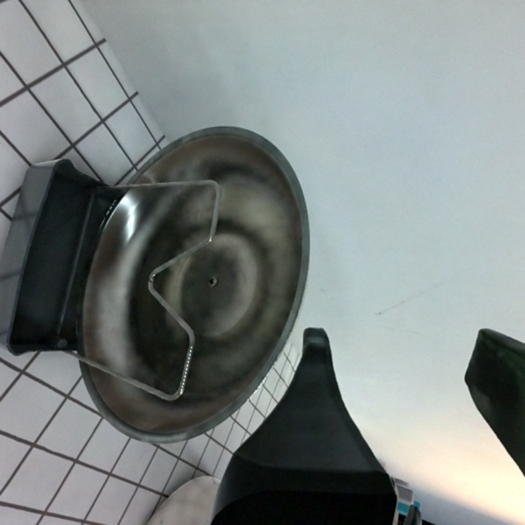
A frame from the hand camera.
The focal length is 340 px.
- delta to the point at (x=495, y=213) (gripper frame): right by 6.0 in, up by 0.3 in, forward by 7.8 in
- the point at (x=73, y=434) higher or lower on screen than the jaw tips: lower
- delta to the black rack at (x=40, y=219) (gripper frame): left by 8.7 in, up by 0.4 in, forward by 6.0 in
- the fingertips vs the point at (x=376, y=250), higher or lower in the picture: lower
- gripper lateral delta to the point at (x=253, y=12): left by 2.3 in
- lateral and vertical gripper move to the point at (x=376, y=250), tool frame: right by 3.0 in, down by 2.0 in
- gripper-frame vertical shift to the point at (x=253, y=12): up by 6.0 in
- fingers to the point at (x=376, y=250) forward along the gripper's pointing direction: 10.7 in
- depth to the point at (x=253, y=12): 9.5 in
